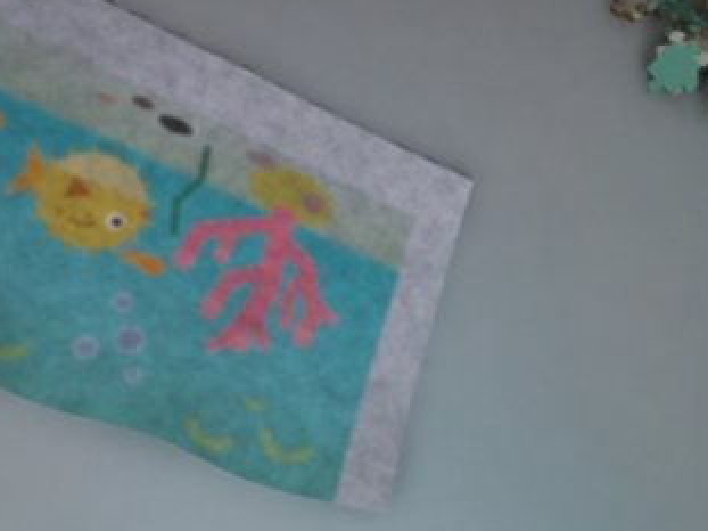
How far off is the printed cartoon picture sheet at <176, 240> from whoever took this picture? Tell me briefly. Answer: Approximately 174 millimetres.
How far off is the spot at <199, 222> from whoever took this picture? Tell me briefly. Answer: About 177 millimetres.
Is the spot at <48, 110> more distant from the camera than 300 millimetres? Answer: no
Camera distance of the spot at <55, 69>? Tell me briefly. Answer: Its depth is about 175 millimetres.
